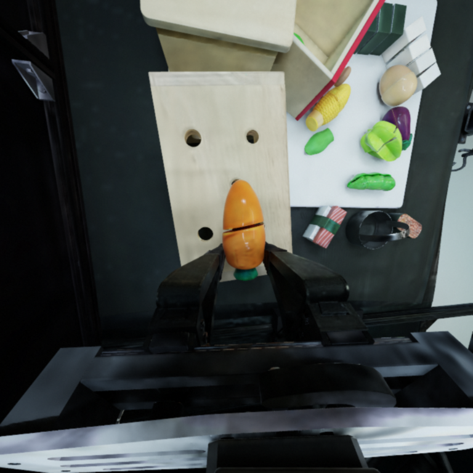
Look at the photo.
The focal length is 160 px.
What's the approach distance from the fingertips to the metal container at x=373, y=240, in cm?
11

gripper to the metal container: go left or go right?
right

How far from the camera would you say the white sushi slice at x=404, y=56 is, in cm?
27

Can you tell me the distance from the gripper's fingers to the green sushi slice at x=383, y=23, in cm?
40

